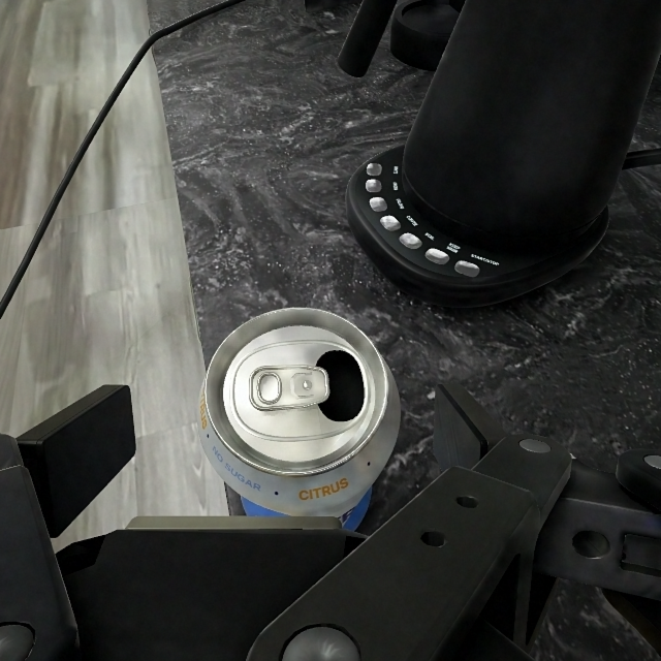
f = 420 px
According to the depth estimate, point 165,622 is 4 cm from the camera.
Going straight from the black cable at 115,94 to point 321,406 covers 52 cm.
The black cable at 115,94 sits 49 cm from the camera.
